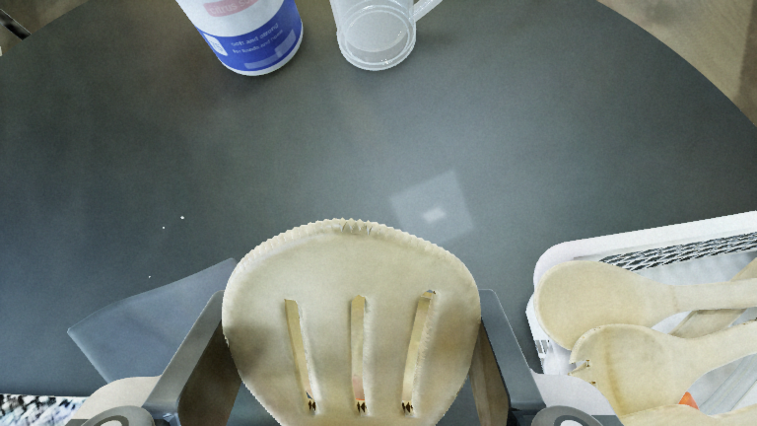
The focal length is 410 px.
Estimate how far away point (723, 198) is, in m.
0.394
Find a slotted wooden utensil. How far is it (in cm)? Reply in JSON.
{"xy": [269, 367], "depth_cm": 10.1}
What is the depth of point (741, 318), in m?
0.360
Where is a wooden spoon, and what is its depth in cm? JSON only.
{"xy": [614, 289], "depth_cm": 27.7}
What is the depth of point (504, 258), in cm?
39.5
